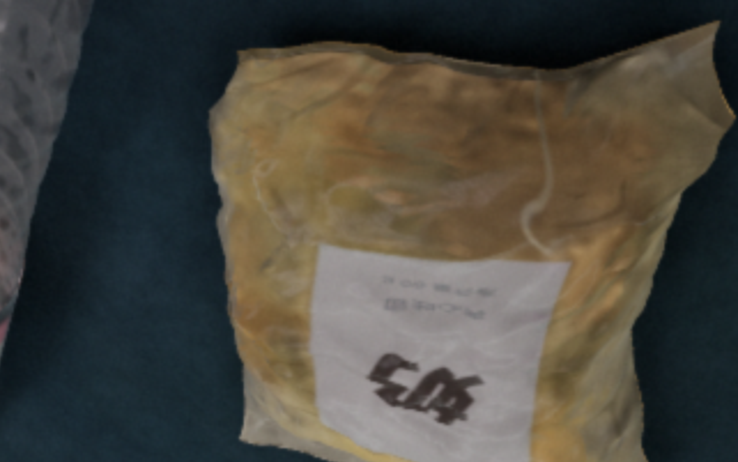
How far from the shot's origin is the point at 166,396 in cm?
25.3

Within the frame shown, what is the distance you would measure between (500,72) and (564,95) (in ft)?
0.040

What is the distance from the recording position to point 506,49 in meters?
0.172

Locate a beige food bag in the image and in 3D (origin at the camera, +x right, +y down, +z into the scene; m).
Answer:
(396,313), at (0.004, 0.016, 0.162)

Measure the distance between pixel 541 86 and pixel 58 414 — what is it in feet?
0.655

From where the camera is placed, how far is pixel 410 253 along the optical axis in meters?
0.155

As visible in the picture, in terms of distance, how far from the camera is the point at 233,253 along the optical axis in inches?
6.63

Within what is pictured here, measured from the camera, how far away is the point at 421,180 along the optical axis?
15.4 centimetres

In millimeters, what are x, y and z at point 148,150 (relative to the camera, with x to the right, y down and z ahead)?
(-57, -21, 198)

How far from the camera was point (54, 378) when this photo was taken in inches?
10.16

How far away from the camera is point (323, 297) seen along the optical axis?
0.539 ft

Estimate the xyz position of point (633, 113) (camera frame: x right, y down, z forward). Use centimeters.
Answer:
(4.5, -2.1, 15.9)

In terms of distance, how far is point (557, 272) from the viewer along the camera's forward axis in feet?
0.520

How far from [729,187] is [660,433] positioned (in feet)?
0.241
